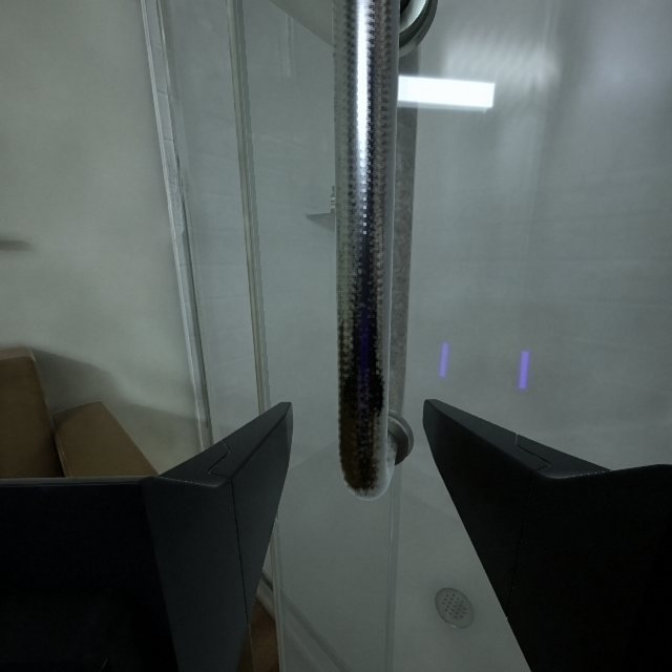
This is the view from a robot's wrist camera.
From the viewpoint of this shot, is the surface at column 255, row 564 under 0.2m away? Write 1 for yes and 0 for no.
Answer:
1
How far is the surface at column 128, row 438 from the surface at column 370, row 48?
Answer:
0.730m
Depth of the surface at column 26, row 39 from the viewer?
Answer:
0.638m
Could you check if the surface at column 128, row 438 is closer to the camera than 0.26m? Write 1 for yes and 0 for no.
Answer:
0
For this image, is the surface at column 345, row 394 less than 0.045m away from the camera? Write 1 for yes and 0 for no.
Answer:
0
